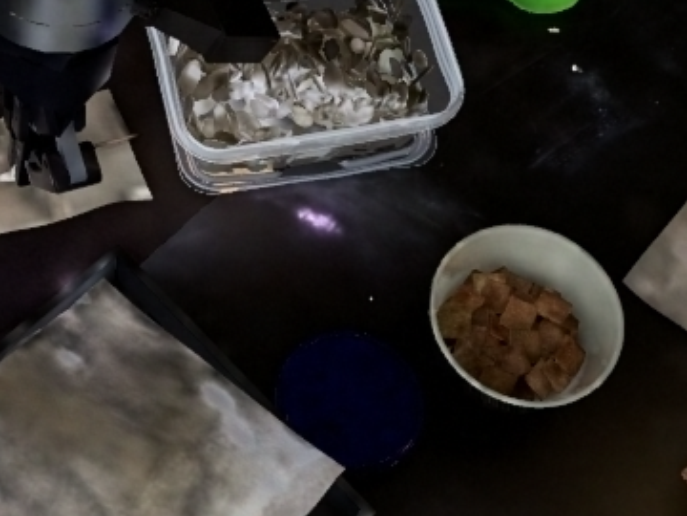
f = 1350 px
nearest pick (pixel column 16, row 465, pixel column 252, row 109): pixel column 16, row 465
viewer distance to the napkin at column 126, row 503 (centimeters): 69
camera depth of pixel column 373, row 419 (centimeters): 81
